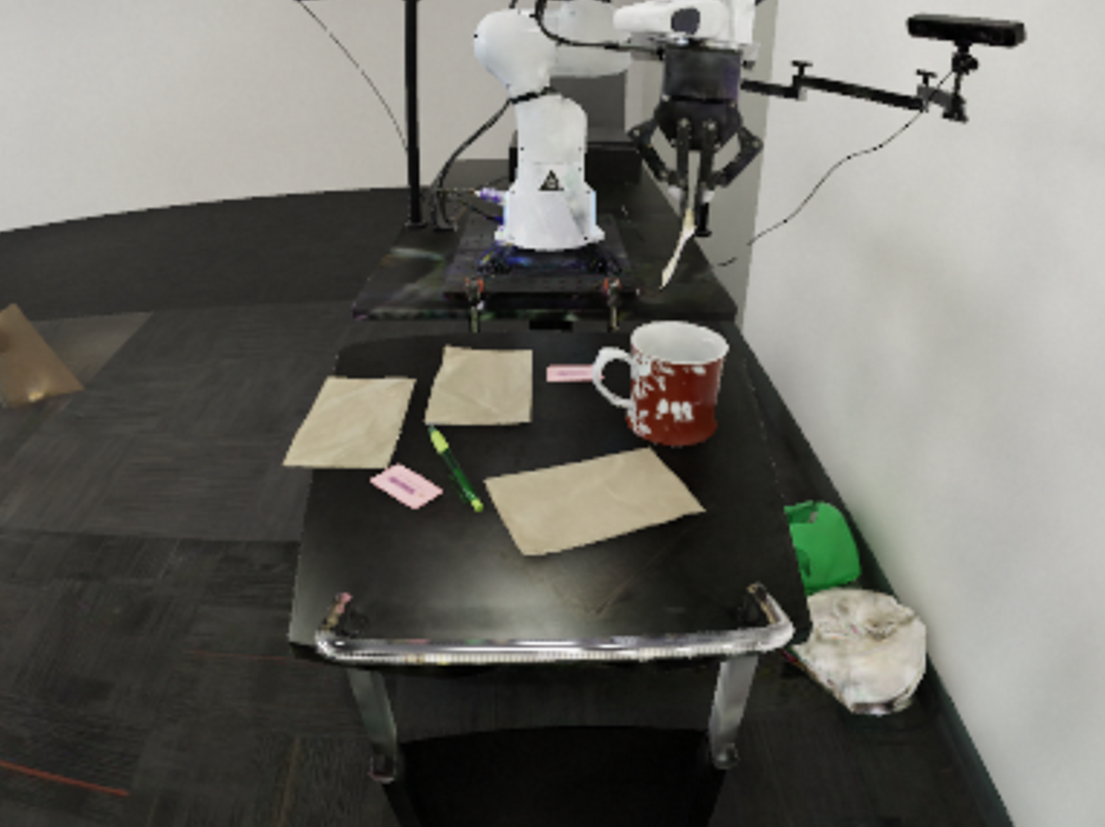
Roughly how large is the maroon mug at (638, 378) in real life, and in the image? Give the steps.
Actual size ~ 11.9 cm
Edges: (593, 371), (717, 390)
Size in the image = sqrt((717 - 593)**2 + (390 - 371)**2) = 125 px
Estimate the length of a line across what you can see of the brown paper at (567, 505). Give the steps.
Actual size ~ 16.3 cm
Edges: (503, 518), (682, 483)
Size in the image = sqrt((682 - 503)**2 + (518 - 483)**2) = 182 px
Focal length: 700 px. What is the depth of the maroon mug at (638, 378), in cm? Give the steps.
Depth = focal length * actual size / size in the image = 700 * 11.9 / 125 = 66.6 cm
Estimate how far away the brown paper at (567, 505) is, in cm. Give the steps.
Depth = focal length * actual size / size in the image = 700 * 16.3 / 182 = 62.7 cm
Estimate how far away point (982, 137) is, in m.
1.24
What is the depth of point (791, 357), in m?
2.42
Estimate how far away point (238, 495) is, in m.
2.03
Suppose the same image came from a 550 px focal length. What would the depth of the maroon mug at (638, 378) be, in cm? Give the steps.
Depth = focal length * actual size / size in the image = 550 * 11.9 / 125 = 52.4 cm
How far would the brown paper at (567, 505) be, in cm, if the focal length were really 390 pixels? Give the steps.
Depth = focal length * actual size / size in the image = 390 * 16.3 / 182 = 34.9 cm
